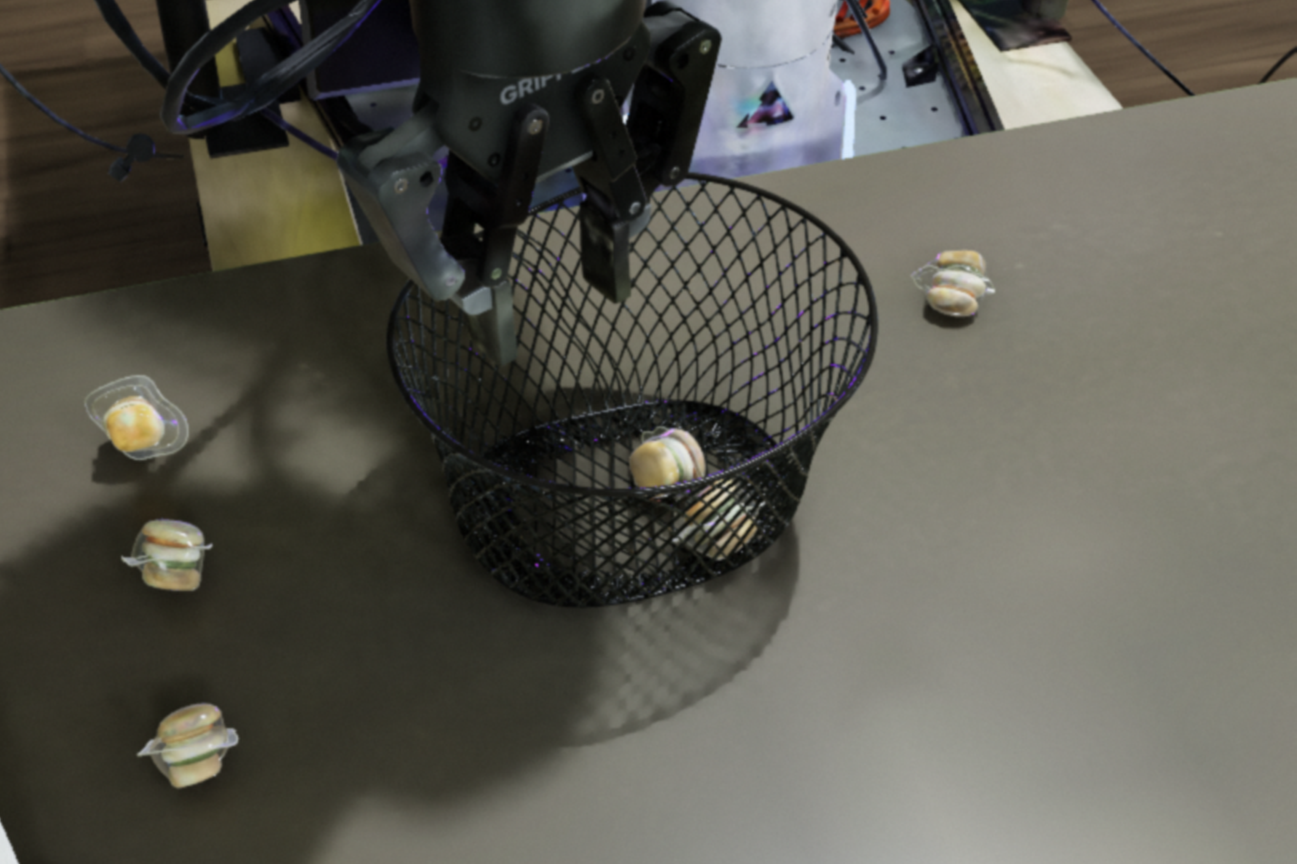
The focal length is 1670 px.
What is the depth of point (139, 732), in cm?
66.3
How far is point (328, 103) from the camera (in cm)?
122.3
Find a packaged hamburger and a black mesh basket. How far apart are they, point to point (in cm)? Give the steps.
Packaged hamburger: at (133, 428), depth ~ 74.3 cm
Black mesh basket: at (809, 441), depth ~ 64.2 cm
Gap across the image ~ 28.1 cm
Depth gap = 74.3 - 64.2 = 10.1 cm
Straight-line distance = sqrt(gap across the image**2 + depth gap**2) = sqrt(28.1**2 + 10.1**2) = 29.9 cm
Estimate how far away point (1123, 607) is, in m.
0.688
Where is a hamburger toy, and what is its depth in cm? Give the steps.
Pixel: (959, 281)
Edge pixels: (929, 302), (985, 263)
Span in the image = sqrt((985 - 929)**2 + (302 - 263)**2) = 68 px
True span ~ 3.1 cm
Depth = focal length * true span / span in the image = 1670 * 3.1 / 68 = 76.1 cm
